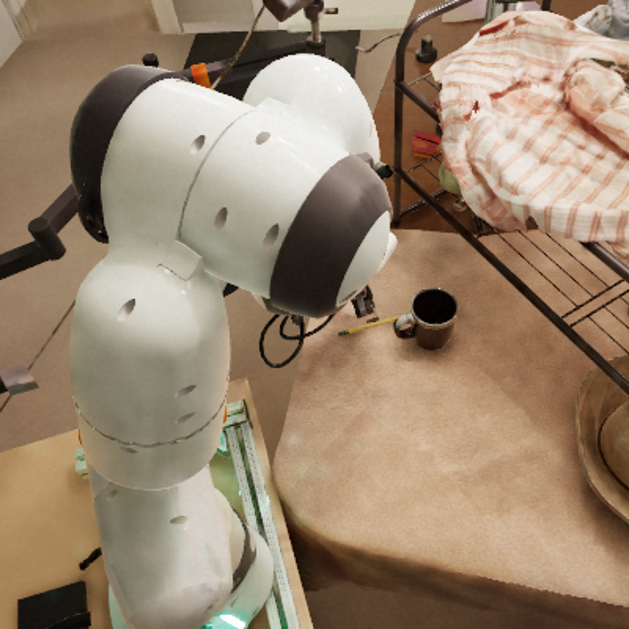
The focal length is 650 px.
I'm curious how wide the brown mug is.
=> 0.077 meters
